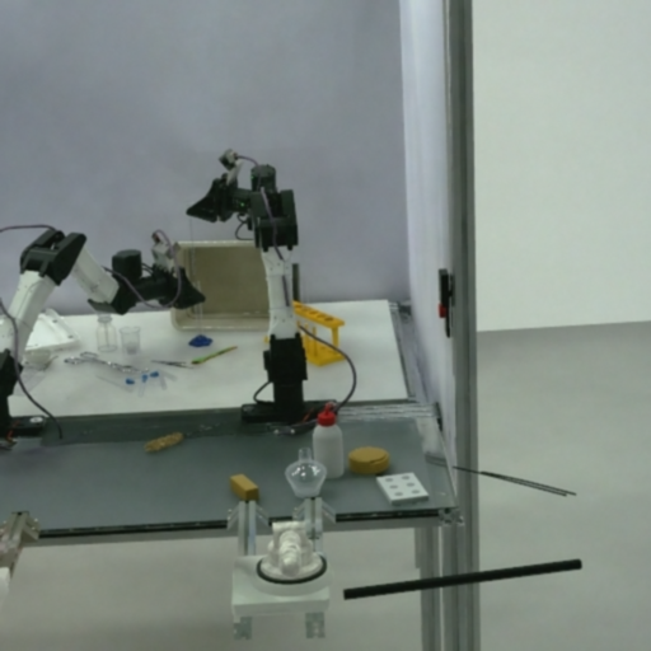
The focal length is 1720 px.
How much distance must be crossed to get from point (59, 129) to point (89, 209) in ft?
0.69

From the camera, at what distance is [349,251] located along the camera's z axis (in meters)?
4.29

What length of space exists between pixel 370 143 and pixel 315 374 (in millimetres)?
687

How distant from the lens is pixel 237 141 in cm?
420.0

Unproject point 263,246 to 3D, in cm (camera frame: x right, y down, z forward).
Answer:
(-12.8, -16.4, 356.1)

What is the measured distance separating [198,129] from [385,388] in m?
0.89

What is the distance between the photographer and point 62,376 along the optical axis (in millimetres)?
3892

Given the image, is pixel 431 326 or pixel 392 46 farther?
pixel 392 46

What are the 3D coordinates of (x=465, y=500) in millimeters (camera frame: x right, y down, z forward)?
(276, 343, 3380)

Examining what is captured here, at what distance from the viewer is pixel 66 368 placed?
394.9 centimetres

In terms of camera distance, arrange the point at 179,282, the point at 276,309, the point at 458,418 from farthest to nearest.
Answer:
the point at 179,282
the point at 276,309
the point at 458,418

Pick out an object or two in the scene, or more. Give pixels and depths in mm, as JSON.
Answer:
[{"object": "white spotting plate", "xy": [399, 485], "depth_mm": 3199}, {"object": "clear beaker", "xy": [132, 336], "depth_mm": 3979}, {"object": "white wash bottle", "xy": [329, 452], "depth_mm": 3247}, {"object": "clear glass jar", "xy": [109, 336], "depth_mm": 4027}, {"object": "yellow ribbed cylinder", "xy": [373, 465], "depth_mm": 3268}, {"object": "spirit burner", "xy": [303, 473], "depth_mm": 3166}]

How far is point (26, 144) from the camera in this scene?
13.740 ft

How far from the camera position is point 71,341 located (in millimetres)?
4121

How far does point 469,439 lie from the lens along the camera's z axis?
334.0 centimetres

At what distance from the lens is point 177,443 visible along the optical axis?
3.48 m

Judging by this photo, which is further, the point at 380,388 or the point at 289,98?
the point at 289,98

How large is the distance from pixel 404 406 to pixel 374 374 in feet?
0.68
